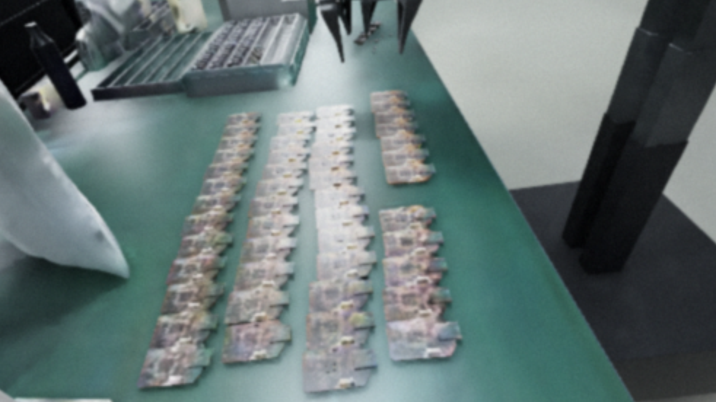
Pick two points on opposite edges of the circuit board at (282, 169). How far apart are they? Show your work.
True size ≈ 6.4 cm
Edge pixels: (262, 171), (307, 168)
Size in pixels = √((307 − 262)² + (171 − 168)²) = 45 px
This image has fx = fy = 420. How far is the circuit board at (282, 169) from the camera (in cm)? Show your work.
Depth = focal length × true size / size in pixels = 420 × 6.4 / 45 = 59.7 cm
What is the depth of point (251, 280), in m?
0.428
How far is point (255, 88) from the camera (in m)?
0.782
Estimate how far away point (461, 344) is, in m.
0.352
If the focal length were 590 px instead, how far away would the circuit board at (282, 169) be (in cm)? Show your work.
Depth = focal length × true size / size in pixels = 590 × 6.4 / 45 = 83.9 cm
